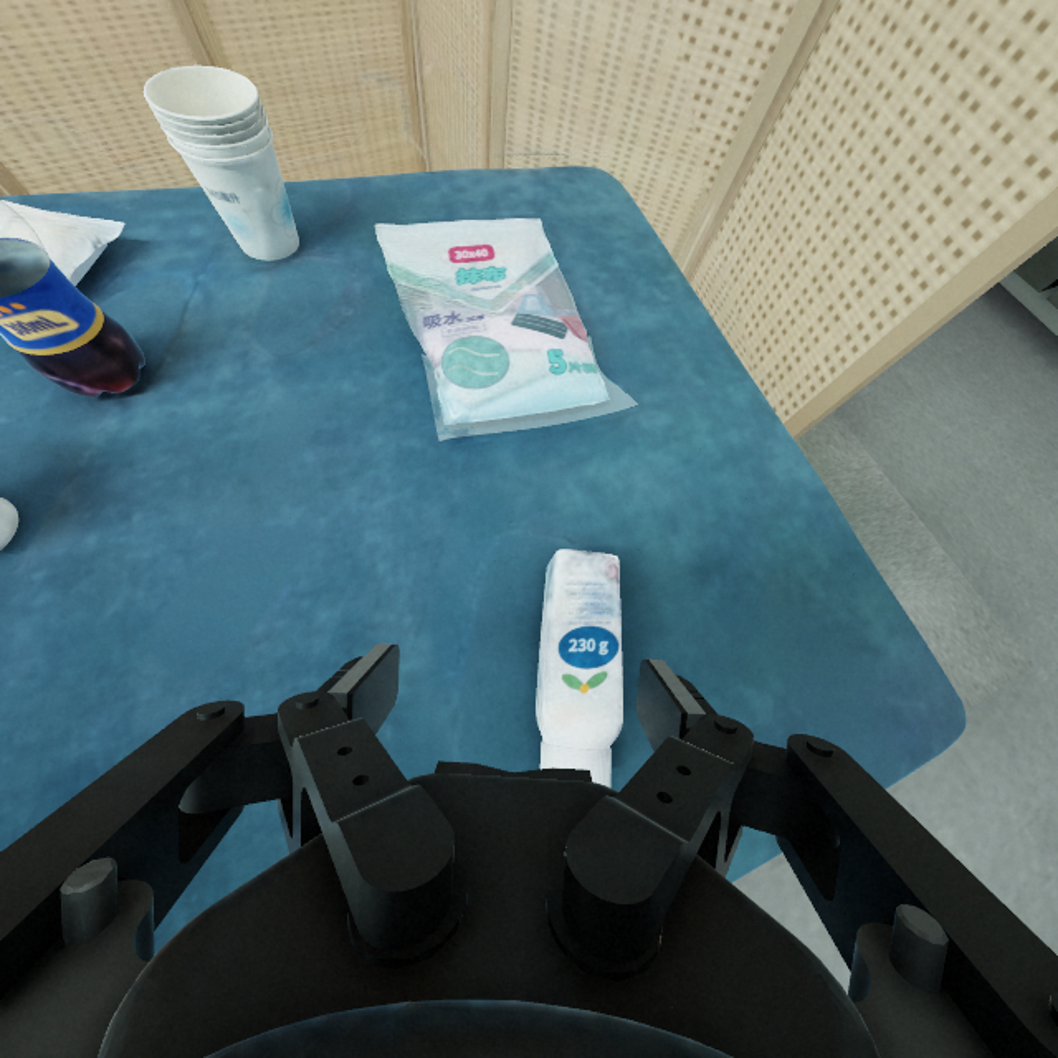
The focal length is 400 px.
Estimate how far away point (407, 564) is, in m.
0.287
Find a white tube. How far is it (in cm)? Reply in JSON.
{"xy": [577, 714], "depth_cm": 22.1}
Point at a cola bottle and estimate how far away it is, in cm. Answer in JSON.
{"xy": [68, 331], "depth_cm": 26.1}
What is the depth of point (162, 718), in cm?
23.4
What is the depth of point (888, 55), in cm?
51.6
